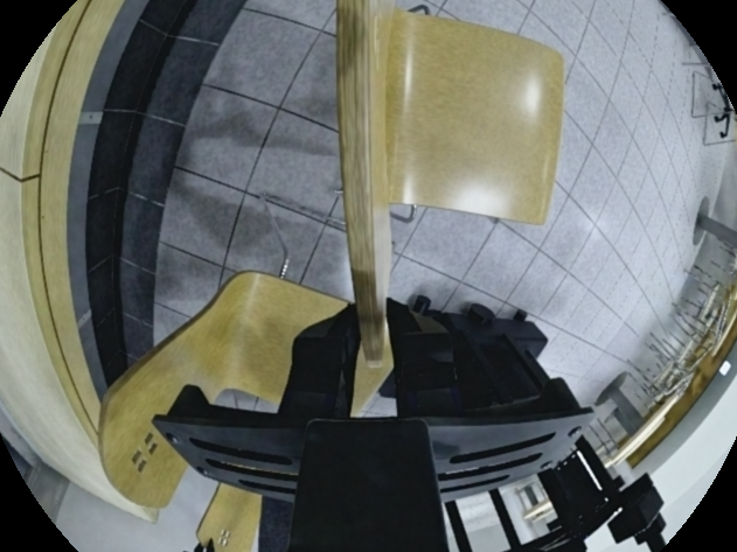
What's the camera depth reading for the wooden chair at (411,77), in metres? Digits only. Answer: 0.39
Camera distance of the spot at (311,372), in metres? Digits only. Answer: 0.09
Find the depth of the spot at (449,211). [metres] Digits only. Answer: 0.97
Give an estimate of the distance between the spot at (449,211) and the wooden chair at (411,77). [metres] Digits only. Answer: 0.63
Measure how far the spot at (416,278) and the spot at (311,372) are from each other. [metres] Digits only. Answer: 1.01
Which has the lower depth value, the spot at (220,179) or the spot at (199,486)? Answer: spot at (220,179)
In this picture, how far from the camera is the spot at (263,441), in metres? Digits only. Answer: 0.06
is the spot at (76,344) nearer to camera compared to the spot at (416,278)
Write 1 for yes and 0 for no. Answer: 1
